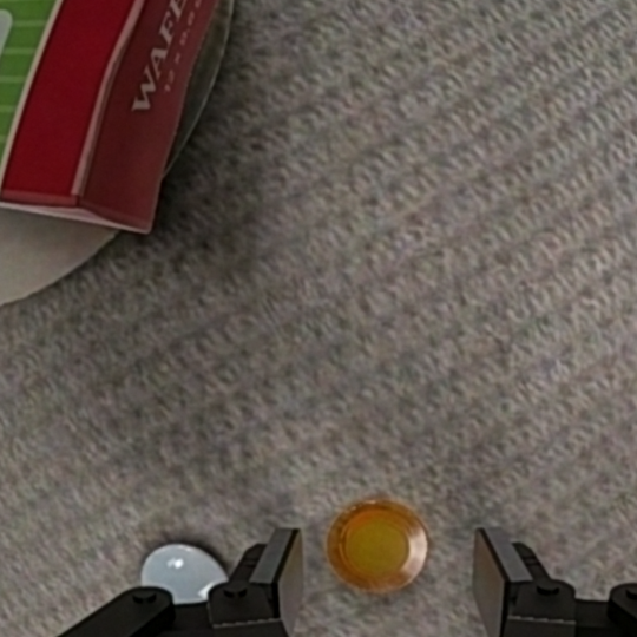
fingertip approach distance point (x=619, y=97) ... 19 millimeters
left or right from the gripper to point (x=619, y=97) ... Right
